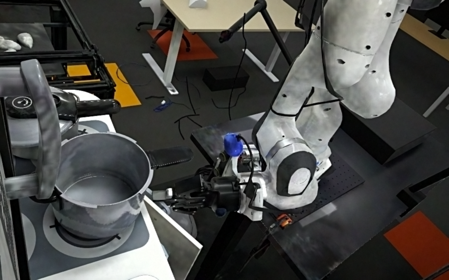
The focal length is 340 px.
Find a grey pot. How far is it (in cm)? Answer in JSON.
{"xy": [84, 183], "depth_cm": 49.9}
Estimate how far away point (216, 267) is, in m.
1.32
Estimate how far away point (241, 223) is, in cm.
110.2
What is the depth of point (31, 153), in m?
0.49
